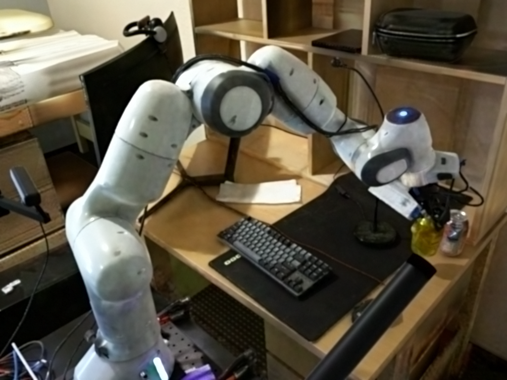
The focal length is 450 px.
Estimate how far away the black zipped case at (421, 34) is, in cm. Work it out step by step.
Physical size ≈ 25.5 cm
Edge pixels: (373, 30), (473, 39)
Size in the image = sqrt((473 - 373)^2 + (39 - 30)^2) = 100 px
Distance from the camera = focal length * physical size / size in the image = 450 * 25.5 / 100 = 114.8 cm
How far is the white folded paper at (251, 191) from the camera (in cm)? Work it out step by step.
Physical size ≈ 29.1 cm
Edge pixels: (219, 192), (300, 191)
Size in the image = sqrt((300 - 219)^2 + (192 - 191)^2) = 81 px
Distance from the camera = focal length * physical size / size in the image = 450 * 29.1 / 81 = 161.7 cm
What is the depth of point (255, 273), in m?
1.24
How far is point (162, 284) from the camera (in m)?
2.07
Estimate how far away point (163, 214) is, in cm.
151.9
